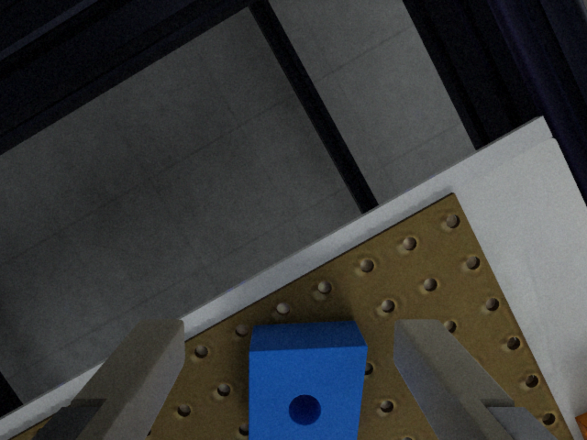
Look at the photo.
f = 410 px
**Of the two, the surface at (73, 281) and the surface at (448, 57), which one is farther back?**
the surface at (73, 281)

**What's the range from the camera to the surface at (447, 392) in cm? No need to be exact. Write numbers in words.**
eleven centimetres

**What's the range from the camera to the surface at (278, 238) in cm? No need to be exact. Write numbers in words.**
one hundred twenty-three centimetres

**Measure the surface at (212, 53) to the surface at (448, 57), straight line. (in cm) No need to be exact. Write numbers in words.**
ninety-nine centimetres

